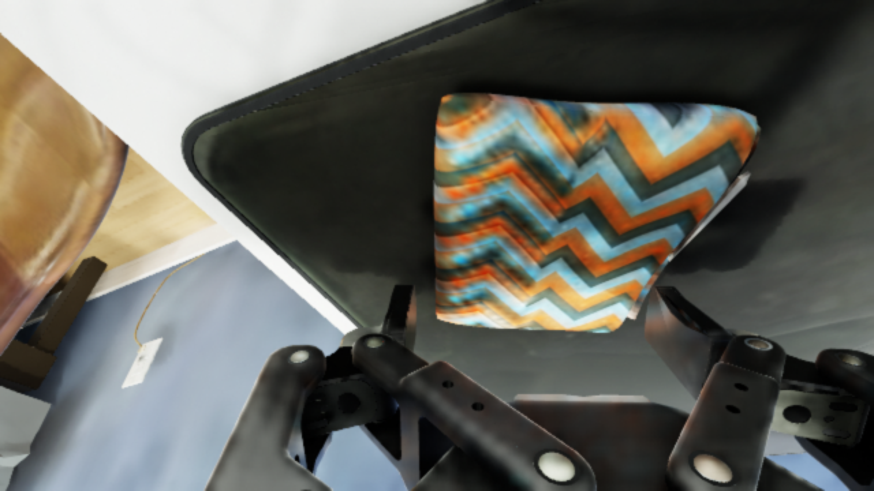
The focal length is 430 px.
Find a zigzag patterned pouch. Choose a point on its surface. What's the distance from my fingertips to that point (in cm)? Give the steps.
Where the fingertips would meet: pixel (522, 294), depth ~ 17.2 cm
Zigzag patterned pouch: pixel (511, 203), depth ~ 12.0 cm
Forward = object depth - fingertip depth = 12.0 - 17.2 = -5.2 cm
Right of the fingertips ~ -1.3 cm
Down from the fingertips ~ -3.1 cm
Total distance = sqrt(forward**2 + right**2 + down**2) = sqrt((-5.2)**2 + (-1.3)**2 + (-3.1)**2) = 6.2 cm
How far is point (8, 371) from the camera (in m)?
1.09
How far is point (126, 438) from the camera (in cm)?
90.9
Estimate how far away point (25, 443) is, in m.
1.05
